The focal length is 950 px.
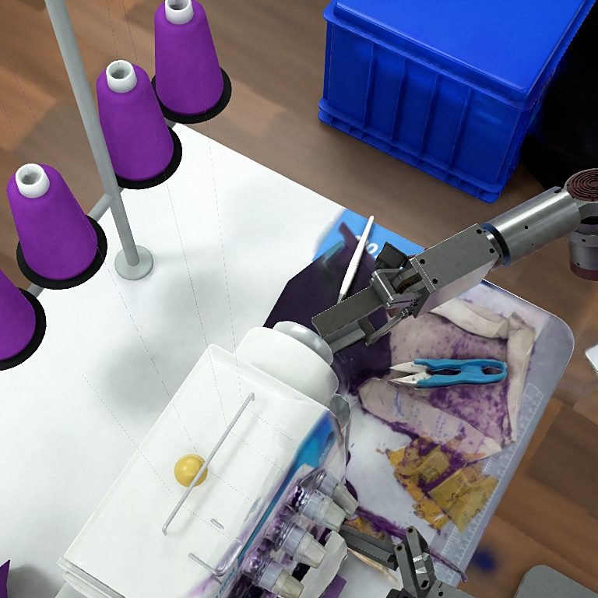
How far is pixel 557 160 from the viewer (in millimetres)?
1880

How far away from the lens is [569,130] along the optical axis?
5.951 ft

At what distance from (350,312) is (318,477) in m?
0.158

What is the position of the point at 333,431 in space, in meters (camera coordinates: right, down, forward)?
(0.029, 0.111, 0.799)

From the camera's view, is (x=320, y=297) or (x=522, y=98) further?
(x=522, y=98)

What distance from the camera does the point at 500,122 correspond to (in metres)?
1.781

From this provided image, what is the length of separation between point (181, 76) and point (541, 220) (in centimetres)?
38.4

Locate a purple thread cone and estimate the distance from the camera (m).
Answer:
(184, 68), 0.915 m

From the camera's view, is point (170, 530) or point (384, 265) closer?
point (170, 530)

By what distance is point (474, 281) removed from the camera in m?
0.972

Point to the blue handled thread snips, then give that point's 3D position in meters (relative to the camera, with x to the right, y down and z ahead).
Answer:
(474, 376), at (0.186, 0.082, 1.009)

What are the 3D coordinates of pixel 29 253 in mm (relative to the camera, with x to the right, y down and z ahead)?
(-242, -41, 857)

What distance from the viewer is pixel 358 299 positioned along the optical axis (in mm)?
882

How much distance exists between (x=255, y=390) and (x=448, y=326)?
13.56 inches

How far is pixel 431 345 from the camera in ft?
3.407

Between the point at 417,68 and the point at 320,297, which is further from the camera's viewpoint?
the point at 417,68

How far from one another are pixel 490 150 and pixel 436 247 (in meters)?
1.002

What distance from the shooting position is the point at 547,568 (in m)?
1.621

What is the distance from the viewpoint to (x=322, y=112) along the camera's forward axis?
2.074m
